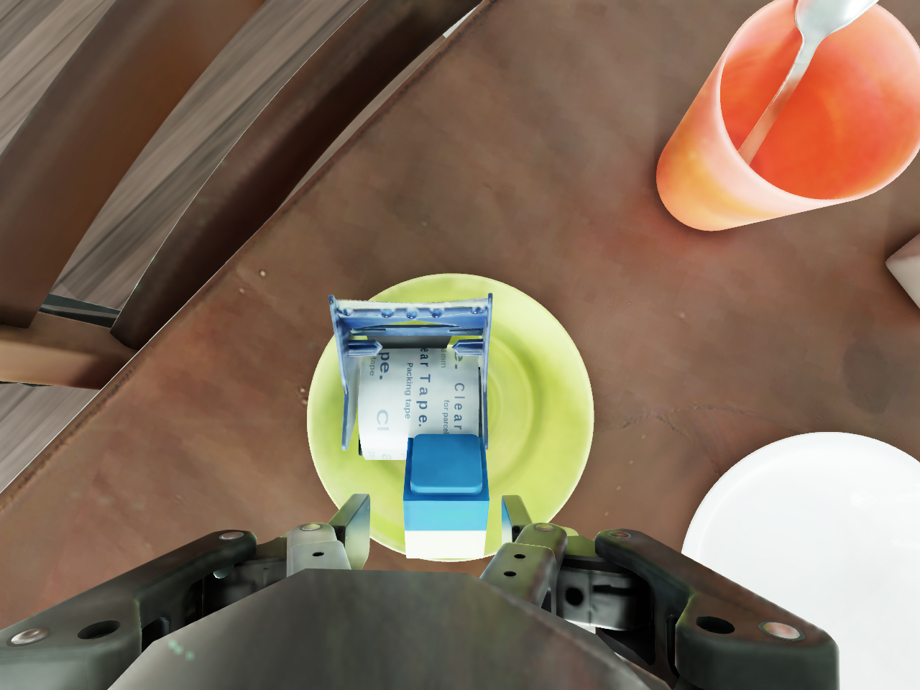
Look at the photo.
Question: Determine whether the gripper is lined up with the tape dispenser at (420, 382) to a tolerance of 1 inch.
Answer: nope

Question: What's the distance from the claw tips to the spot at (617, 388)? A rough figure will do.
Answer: 5 inches

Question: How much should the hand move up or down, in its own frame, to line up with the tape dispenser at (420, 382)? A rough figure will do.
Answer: up by 2 inches

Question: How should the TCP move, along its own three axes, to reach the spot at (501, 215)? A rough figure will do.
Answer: right by 1 inch, up by 5 inches, forward by 3 inches

